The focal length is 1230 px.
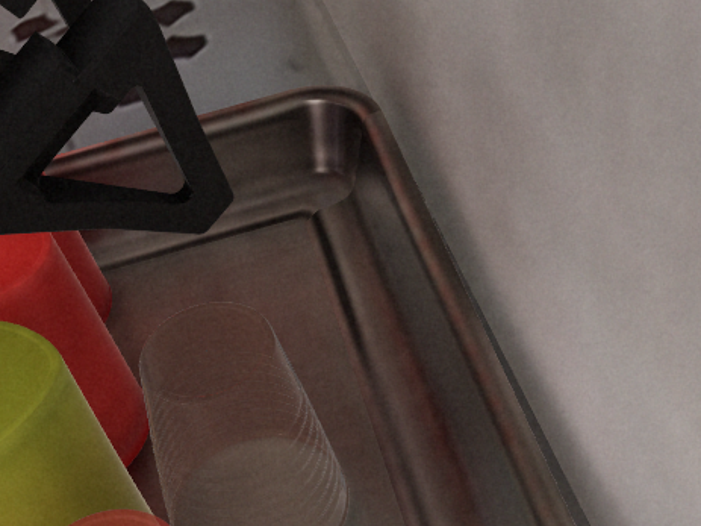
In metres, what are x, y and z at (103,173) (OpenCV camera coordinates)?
(-0.126, -0.046, 0.622)

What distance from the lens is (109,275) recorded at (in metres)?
0.612

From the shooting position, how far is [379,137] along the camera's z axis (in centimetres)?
58.9

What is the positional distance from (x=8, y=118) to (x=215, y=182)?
73 mm

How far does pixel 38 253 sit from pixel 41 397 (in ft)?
0.330

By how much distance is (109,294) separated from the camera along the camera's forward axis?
0.596 meters

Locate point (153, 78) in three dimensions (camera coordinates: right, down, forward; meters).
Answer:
(-0.047, -0.044, 0.289)

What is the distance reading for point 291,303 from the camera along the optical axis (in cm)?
57.6

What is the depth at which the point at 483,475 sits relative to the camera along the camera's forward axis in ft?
1.541

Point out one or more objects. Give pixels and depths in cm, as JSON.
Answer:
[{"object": "clear cup", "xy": [262, 426], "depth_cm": 42.7}]

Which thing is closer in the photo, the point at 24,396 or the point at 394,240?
the point at 24,396

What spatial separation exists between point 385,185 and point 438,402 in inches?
4.44

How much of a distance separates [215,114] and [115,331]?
125 mm

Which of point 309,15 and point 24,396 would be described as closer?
point 24,396

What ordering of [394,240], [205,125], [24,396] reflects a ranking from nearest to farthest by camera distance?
[24,396] < [394,240] < [205,125]

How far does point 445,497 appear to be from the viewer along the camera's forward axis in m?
0.485

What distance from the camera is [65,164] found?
2.024 ft

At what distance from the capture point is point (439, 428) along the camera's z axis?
1.669 feet
